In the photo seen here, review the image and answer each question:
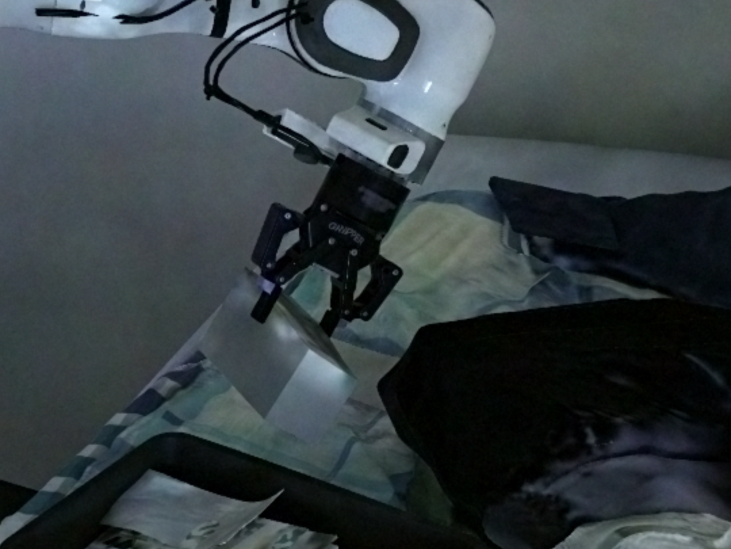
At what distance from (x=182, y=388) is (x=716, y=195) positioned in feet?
2.002

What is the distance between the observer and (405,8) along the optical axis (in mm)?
2439

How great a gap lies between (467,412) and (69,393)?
1.380 m

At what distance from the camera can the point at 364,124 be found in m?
2.420

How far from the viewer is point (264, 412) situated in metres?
2.401

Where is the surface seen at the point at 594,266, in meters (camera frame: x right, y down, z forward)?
(0.246, -0.009, 2.928)

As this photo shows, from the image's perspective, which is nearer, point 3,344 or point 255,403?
point 255,403

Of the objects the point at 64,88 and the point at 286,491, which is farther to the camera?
the point at 64,88

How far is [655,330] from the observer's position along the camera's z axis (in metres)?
2.630

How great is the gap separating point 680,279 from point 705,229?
6.1 centimetres

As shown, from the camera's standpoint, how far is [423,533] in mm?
2380

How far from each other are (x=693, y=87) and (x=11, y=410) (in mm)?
1154

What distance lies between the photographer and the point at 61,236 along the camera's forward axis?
11.915ft

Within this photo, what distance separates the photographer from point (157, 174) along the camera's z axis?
3.525 metres

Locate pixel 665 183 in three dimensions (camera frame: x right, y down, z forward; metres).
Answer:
(0.349, -0.106, 3.177)

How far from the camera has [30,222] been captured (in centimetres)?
364.0

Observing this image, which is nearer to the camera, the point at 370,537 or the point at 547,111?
the point at 370,537
